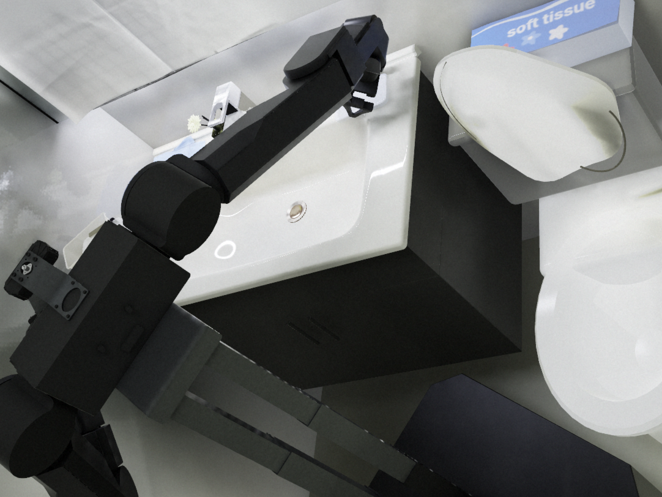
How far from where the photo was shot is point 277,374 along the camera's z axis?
2454 mm

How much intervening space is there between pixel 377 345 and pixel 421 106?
1.928 ft

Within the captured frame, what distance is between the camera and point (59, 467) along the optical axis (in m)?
1.460

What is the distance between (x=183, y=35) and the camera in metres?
1.880

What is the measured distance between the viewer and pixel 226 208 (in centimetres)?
234.0

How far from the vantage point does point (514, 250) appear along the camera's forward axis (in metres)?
2.282

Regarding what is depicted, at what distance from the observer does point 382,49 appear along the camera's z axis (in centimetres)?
186.1

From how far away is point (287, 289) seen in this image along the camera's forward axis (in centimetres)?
203.8

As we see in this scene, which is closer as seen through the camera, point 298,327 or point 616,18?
point 616,18

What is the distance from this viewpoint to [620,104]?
6.037ft

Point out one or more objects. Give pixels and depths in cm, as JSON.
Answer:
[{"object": "white oval slab", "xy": [513, 123], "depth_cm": 188.9}]

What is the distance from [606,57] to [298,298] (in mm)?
823

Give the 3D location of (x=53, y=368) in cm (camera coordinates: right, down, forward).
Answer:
(-40.0, 17.3, 135.2)

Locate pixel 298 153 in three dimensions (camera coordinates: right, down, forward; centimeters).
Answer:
(-7.7, -22.3, 218.2)

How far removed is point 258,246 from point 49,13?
0.711 meters

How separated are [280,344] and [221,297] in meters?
0.254

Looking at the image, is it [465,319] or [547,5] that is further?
[465,319]
